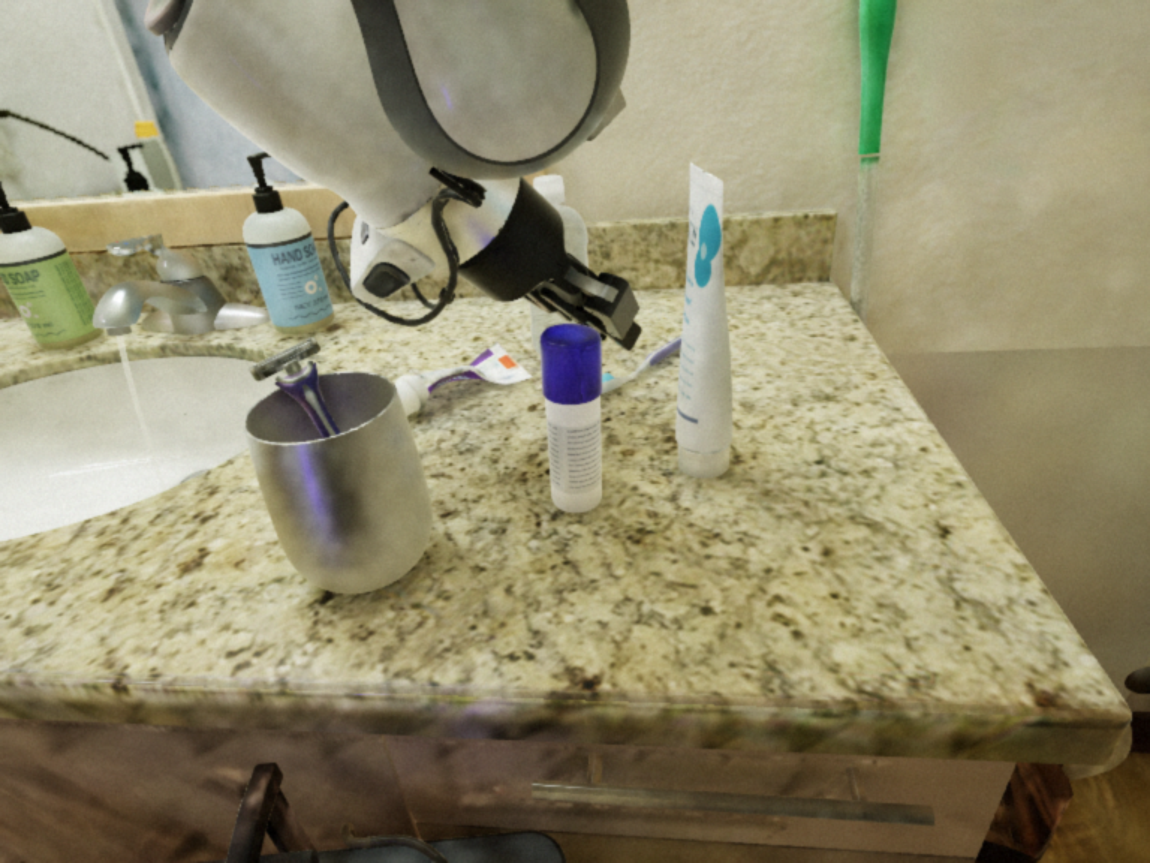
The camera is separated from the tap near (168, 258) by 28.8 in.
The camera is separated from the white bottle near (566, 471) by 16.2 in.
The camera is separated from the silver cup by 13.8 in.
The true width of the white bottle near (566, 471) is 1.3 in.
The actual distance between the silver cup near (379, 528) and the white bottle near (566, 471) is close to 4.7 in.
